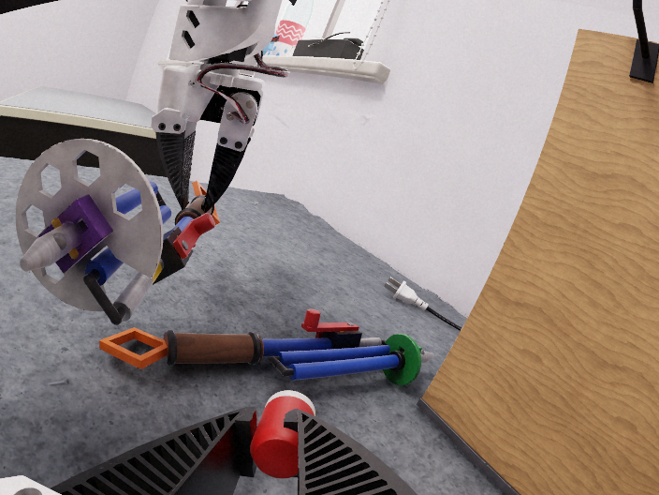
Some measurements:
<question>Measured from the camera, is the green disc seen at (413, 351) farther than the white disc seen at (91, 204)?</question>
<answer>yes</answer>
<question>What's the range from the camera to the spot at (615, 110), in cm? Reply in plain English.</question>
<answer>About 13.3 centimeters.</answer>
<question>From where the camera is, is the white plug seen at (403, 291) the more distant one compared to the spot at (307, 306)?</question>
<answer>yes</answer>
<question>How far is the spot at (220, 88) from me, looking through this camera, in cm? Reply in plain English.</question>
<answer>Maybe 20.0 centimeters.</answer>
<question>How far does the spot at (547, 393) lie from the point of view of this shot, in cm? Reply in plain English.</question>
<answer>Somewhere near 15.1 centimeters.</answer>
